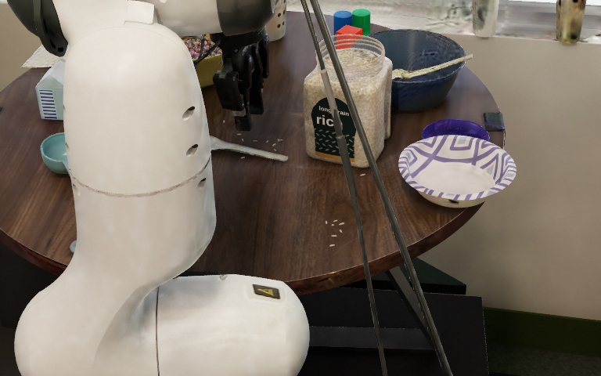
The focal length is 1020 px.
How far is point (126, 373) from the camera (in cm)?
85.5
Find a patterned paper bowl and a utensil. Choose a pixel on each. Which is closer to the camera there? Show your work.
Patterned paper bowl: pixel (472, 182), depth ≈ 133.0 cm
Utensil: pixel (397, 72), depth ≈ 151.6 cm
Depths: 133.0 < 151.6
Closer: patterned paper bowl
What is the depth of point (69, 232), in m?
1.266
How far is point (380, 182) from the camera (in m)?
0.751
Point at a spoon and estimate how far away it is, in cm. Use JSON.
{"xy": [216, 142], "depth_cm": 142.6}
